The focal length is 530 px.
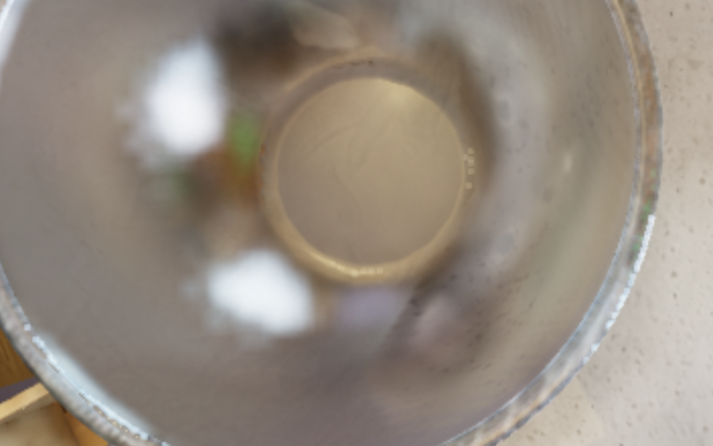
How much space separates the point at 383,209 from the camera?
0.225 m

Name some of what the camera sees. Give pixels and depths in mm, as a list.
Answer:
- steel mixing bowl (367, 236): 227 mm

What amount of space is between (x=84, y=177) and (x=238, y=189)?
5.1 cm

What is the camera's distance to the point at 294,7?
8.64 inches

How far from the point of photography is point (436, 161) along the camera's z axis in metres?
0.219

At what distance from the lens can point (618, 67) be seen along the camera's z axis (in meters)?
0.137

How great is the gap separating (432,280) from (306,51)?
107 mm

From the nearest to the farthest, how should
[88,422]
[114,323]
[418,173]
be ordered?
[88,422] → [114,323] → [418,173]

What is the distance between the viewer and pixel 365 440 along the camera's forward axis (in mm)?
164

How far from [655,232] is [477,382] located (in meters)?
0.101

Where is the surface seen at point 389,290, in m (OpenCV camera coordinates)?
(0.016, 0.028, 0.220)

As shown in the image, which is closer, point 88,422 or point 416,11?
point 88,422

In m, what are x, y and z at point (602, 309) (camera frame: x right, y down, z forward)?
(0.066, 0.023, 0.130)

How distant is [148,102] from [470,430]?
0.542ft

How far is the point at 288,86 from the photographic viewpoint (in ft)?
0.769

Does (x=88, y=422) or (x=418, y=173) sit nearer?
(x=88, y=422)

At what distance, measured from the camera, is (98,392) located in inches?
6.80

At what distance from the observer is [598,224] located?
150 mm
